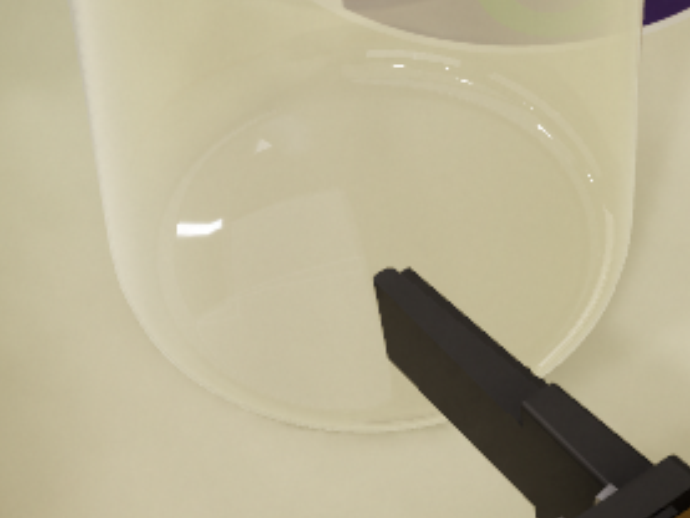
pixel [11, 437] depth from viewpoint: 472mm
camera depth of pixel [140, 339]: 485mm
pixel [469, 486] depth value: 461mm
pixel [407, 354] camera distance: 387mm
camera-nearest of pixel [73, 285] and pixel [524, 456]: pixel [524, 456]
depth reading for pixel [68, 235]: 502mm
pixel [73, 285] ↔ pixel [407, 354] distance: 122mm
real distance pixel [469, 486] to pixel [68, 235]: 93mm
